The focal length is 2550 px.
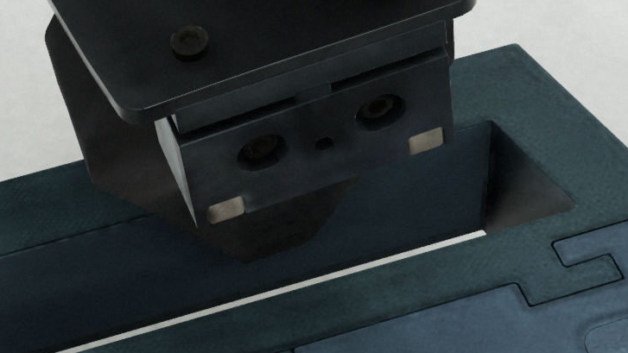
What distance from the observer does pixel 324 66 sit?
29.3 centimetres

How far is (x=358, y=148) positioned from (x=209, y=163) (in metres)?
0.019

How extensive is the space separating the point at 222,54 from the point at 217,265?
135 millimetres

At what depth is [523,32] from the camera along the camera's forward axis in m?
0.549

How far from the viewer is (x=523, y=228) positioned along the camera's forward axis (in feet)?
1.327

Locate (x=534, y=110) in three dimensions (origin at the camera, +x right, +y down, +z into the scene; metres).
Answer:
(0.036, -0.011, 0.421)

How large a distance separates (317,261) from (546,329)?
0.178ft

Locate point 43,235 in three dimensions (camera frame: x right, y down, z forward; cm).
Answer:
(-4.3, 0.9, 40.5)

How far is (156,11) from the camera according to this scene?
0.296 metres

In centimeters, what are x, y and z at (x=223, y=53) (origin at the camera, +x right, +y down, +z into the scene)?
(-1.0, -1.4, 29.1)

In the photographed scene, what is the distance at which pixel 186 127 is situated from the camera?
0.292 metres

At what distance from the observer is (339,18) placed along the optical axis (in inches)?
11.54

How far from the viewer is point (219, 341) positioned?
0.391 metres

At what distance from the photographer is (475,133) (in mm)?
421

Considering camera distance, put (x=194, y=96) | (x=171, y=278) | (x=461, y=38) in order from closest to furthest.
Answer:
(x=194, y=96) → (x=171, y=278) → (x=461, y=38)

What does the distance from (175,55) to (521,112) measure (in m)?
0.139

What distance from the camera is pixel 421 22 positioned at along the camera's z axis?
294 millimetres

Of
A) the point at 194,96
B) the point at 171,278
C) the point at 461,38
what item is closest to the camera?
the point at 194,96

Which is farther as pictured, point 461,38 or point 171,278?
point 461,38

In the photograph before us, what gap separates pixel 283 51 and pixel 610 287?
0.121 metres

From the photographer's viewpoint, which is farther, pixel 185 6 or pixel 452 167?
pixel 452 167

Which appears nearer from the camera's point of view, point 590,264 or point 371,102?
point 371,102

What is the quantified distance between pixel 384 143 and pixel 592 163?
0.369 feet
